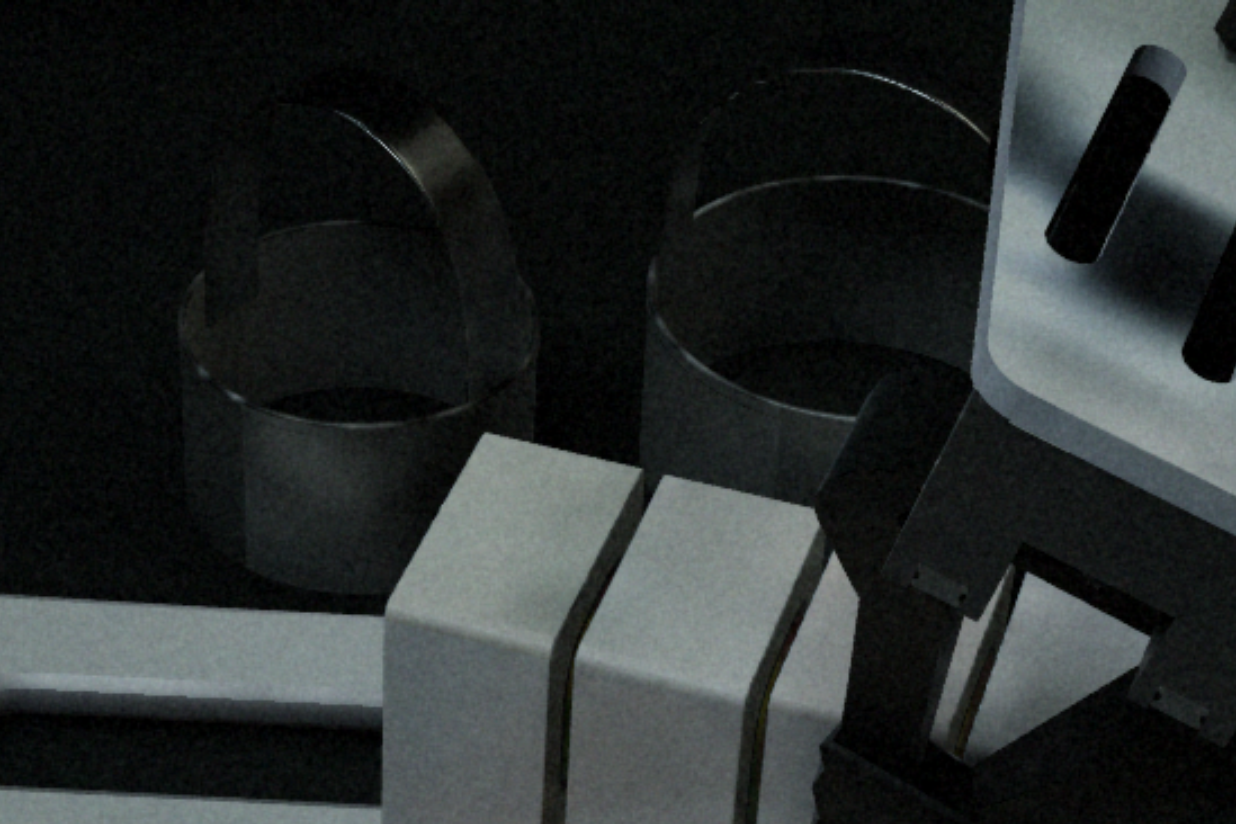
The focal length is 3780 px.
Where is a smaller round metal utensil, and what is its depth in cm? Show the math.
Pixel: (359, 320)
Endpoints: (359, 67), (359, 593)
Size in the image = 593 − 67 = 526 px
True size ≈ 8.1 cm
Depth = focal length × true size / size in the image = 3780 × 8.1 / 526 = 58.2 cm
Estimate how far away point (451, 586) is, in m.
0.440
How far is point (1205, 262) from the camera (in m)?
0.340
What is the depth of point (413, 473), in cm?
57.3
